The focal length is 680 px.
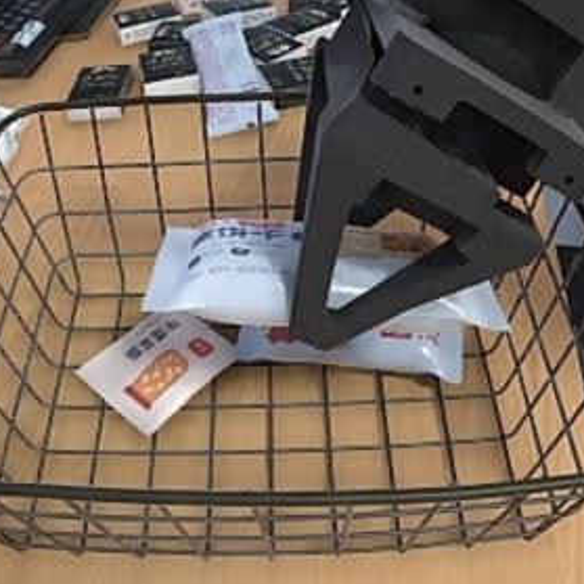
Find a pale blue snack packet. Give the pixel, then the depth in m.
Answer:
(206, 283), 0.208 m

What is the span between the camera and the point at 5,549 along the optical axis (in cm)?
29.3

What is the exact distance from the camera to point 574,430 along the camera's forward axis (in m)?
0.330

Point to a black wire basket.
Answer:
(86, 492)

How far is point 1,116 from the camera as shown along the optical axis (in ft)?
1.696

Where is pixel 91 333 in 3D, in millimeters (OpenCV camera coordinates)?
(-117, 25, 384)

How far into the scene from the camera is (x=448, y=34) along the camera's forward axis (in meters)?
0.161

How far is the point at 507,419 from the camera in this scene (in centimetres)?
33.7

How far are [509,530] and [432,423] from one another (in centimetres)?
6.9

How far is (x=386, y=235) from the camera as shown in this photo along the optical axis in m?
0.236

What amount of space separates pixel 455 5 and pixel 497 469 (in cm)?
23.5

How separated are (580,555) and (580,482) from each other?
0.427 feet

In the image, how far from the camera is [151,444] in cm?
33.4

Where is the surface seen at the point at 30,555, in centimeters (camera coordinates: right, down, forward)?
(-12.5, 12.6, 29.2)

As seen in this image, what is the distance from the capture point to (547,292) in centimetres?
39.7
